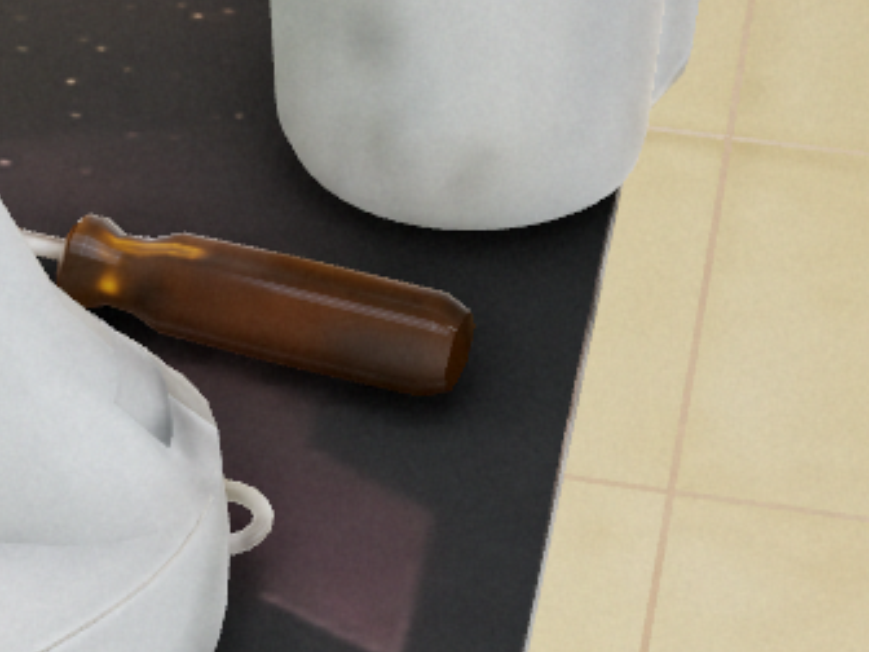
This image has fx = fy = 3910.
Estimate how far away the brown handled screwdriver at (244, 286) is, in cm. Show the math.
Physical size ~ 2.4 cm
Edges: (229, 351), (254, 248)
Size in the image = sqrt((254 - 229)**2 + (351 - 248)**2) = 106 px
Depth = focal length * physical size / size in the image = 3910 * 2.4 / 106 = 88.5 cm
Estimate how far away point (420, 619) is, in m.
0.84
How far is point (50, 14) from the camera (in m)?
1.00
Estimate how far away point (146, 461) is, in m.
0.81
